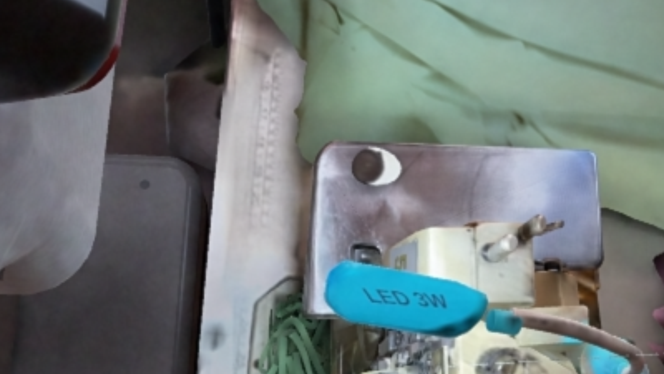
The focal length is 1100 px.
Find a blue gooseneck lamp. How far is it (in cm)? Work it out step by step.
Pixel: (410, 313)
Edges: (325, 286), (482, 316)
Span in the image = √((482 - 325)² + (316 - 286)²) = 160 px
True span ≈ 8.0 cm
Depth = focal length · true span / span in the image = 1100 · 8.0 / 160 = 55.0 cm
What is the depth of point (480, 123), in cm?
92.3
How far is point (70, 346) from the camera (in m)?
1.261
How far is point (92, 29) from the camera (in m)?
0.368
